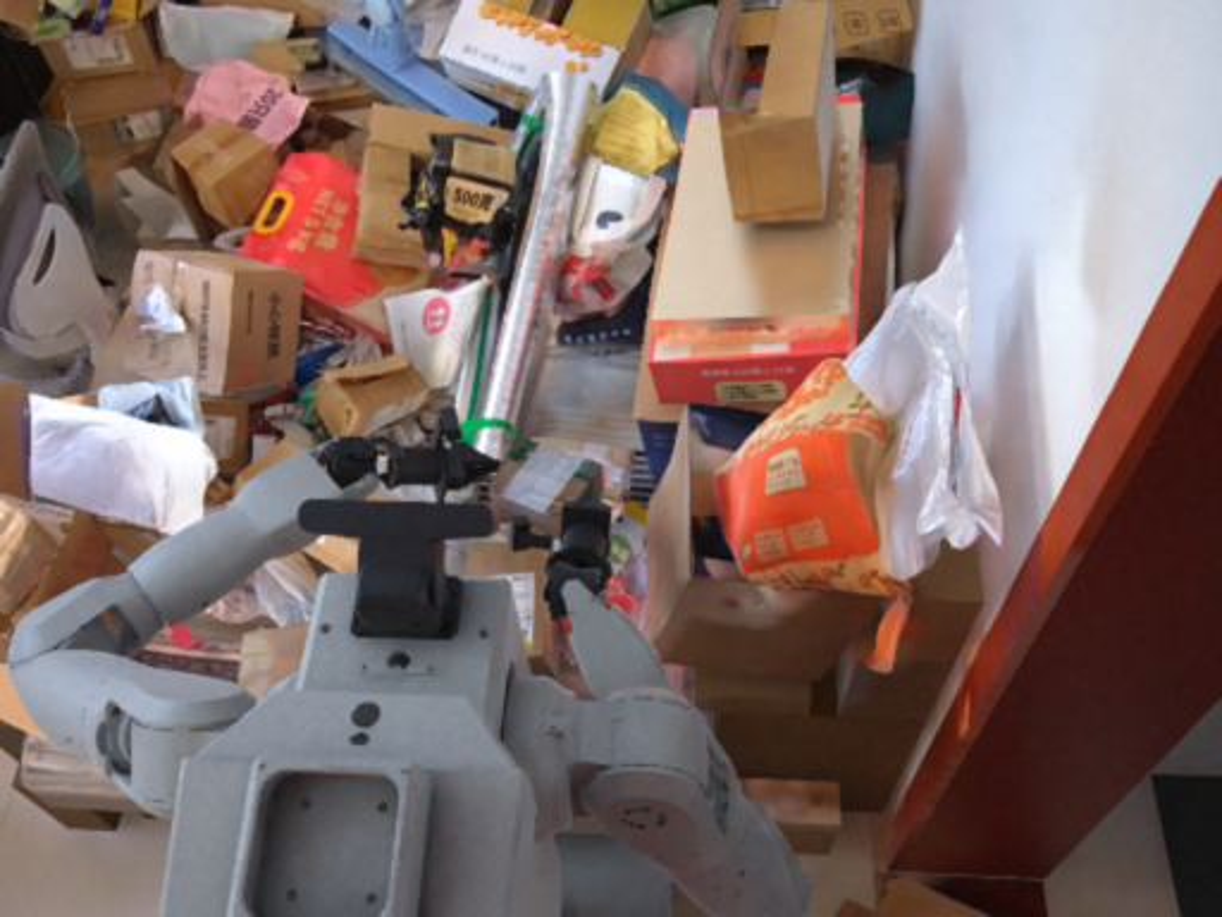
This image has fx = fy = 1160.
> width of the black snack pack near column 483, row 192?
A: 0.1 m
B: 0.3 m
C: 0.5 m
D: 0.2 m
D: 0.2 m
> Tell me how far into the scene the large white mailer near column 932, row 462 sits, measured from the camera.
A: 1.3 m
B: 0.6 m
C: 0.3 m
A: 1.3 m
> Tell me how far into the scene the black snack pack near column 483, row 192 sits, measured from the camera.
A: 2.0 m
B: 0.9 m
C: 1.3 m
A: 2.0 m
> Can you tell me which is farther away, the open brown carton near column 695, row 624 or the large brown carton near column 215, row 297?
A: the large brown carton
B: the open brown carton
A: the large brown carton
